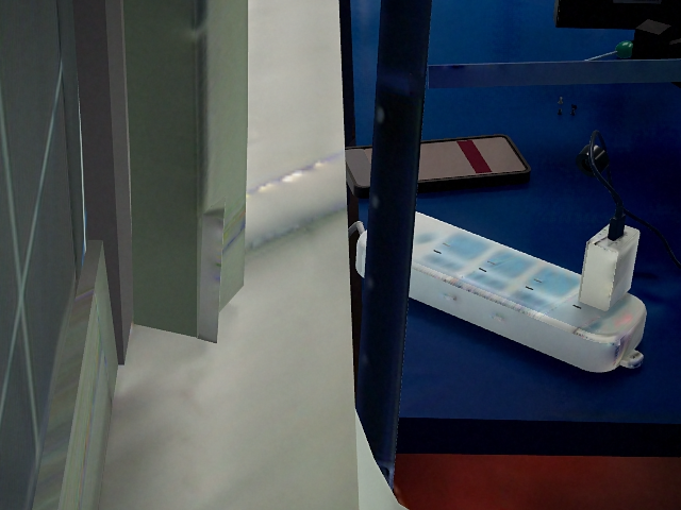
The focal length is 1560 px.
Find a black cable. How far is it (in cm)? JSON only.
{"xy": [593, 165], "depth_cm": 116.8}
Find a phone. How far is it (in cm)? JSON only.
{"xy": [496, 153], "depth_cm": 144.2}
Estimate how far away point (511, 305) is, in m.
1.20
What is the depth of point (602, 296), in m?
1.19
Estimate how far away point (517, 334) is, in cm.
120.2
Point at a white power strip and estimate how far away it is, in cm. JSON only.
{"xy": [498, 306], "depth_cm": 120.2}
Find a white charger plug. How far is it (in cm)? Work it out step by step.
Position in the image: (598, 262)
Edge pixels: (600, 308), (618, 206)
Size in the image = sqrt((618 - 600)**2 + (308 - 206)**2) = 104 px
Real size ~ 8.2 cm
Distance = focal length * real size / size in the image = 1560 * 8.2 / 104 = 123.0 cm
